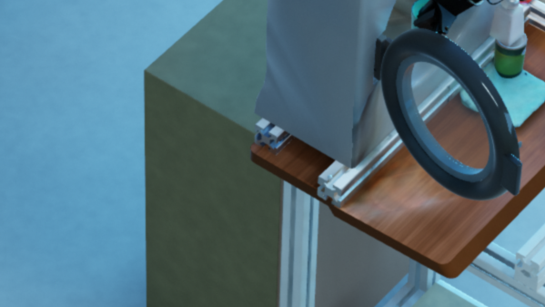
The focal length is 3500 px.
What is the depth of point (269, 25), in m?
4.665
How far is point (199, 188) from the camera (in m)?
5.222
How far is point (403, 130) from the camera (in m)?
4.669
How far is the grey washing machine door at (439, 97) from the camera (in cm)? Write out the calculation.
True size ~ 24.8 cm
Endpoints: (406, 30), (491, 199)
Size in the image = sqrt((491 - 406)**2 + (199 - 30)**2) = 189 px
Distance = focal length * true size / size in the image = 3500 * 24.8 / 189 = 459.3 cm
